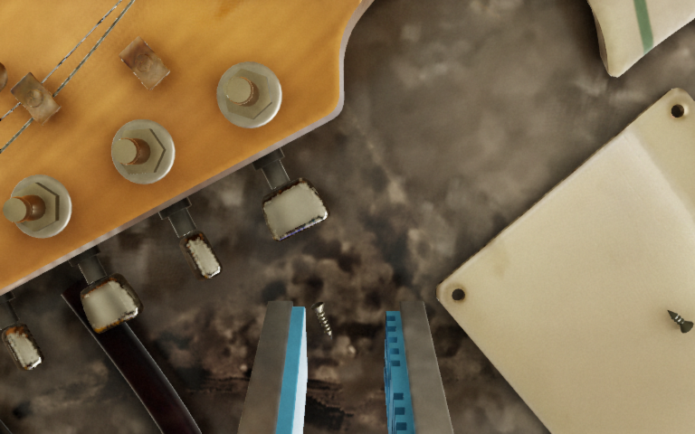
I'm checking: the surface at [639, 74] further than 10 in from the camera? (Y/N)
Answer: N
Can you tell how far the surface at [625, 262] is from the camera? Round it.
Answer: 18 cm
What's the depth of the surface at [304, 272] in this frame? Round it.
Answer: 19 cm
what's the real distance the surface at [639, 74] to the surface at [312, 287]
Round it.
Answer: 11 cm
